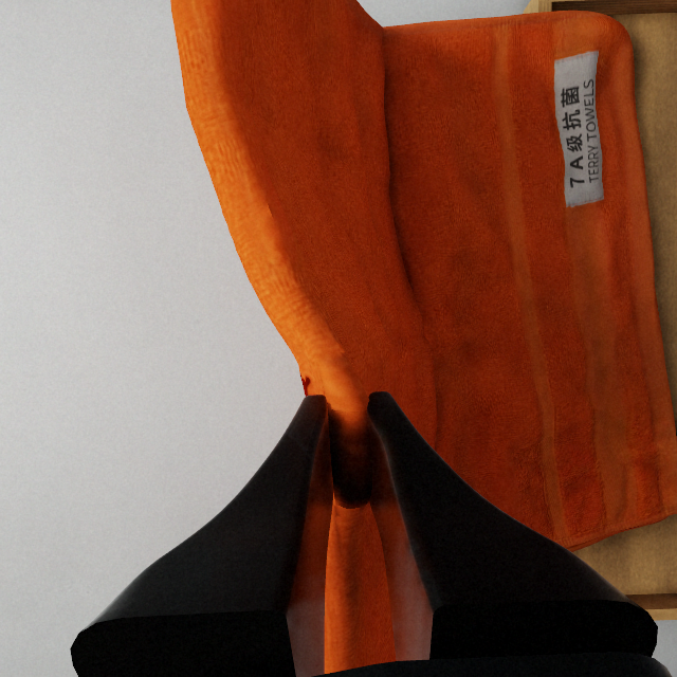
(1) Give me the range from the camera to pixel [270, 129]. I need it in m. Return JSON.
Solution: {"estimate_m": 0.157}
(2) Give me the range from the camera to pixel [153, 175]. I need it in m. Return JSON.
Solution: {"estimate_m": 0.335}
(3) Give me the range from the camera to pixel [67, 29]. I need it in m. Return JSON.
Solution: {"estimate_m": 0.326}
